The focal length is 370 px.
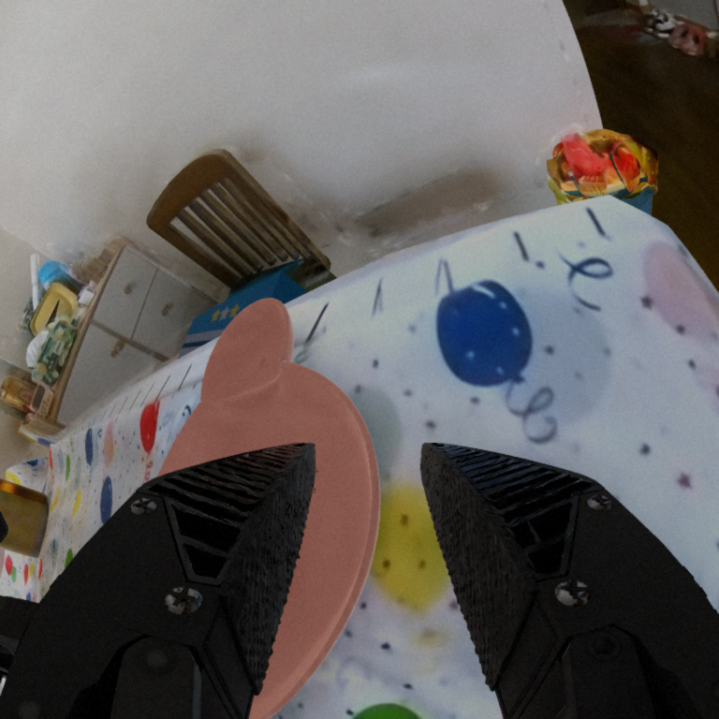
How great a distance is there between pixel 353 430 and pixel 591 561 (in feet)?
0.345

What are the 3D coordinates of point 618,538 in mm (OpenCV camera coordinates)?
(39, 27, 42)

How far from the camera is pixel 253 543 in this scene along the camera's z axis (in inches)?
1.91

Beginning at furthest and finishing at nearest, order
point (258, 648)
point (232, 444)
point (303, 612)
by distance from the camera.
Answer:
point (232, 444) → point (303, 612) → point (258, 648)

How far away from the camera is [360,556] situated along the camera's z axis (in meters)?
0.122

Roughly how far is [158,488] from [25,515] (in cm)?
72.1

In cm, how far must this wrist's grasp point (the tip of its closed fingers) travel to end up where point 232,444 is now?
12.0

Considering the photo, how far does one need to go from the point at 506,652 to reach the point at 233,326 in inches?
8.28

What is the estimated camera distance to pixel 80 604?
29 mm

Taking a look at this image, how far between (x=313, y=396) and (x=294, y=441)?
31mm

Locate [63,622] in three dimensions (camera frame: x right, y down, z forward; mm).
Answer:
(-34, 30, 25)

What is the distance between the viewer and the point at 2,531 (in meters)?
0.194

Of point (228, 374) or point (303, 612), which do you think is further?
point (228, 374)

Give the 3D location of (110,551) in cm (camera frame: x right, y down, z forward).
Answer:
(-3.6, 2.8, 4.0)

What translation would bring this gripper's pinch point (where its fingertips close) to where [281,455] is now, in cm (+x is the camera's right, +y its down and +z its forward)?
(-2.1, -0.6, -2.2)

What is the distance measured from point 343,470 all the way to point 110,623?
0.126 m

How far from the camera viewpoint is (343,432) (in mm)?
150

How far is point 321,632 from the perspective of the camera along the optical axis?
11.7 cm

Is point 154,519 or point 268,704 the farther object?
point 268,704

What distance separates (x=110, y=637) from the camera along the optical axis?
26 millimetres

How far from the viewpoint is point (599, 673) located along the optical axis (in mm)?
22

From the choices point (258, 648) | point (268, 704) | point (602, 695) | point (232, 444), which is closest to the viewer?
point (602, 695)

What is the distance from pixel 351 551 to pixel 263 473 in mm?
80

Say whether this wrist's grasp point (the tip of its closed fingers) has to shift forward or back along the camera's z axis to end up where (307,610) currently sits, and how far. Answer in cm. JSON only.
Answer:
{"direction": "forward", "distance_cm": 2.5}

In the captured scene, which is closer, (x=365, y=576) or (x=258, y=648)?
(x=258, y=648)

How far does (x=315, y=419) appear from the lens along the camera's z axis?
0.166 meters

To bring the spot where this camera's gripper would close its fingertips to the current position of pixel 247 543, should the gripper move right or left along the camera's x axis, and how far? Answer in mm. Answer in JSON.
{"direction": "left", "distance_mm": 18}
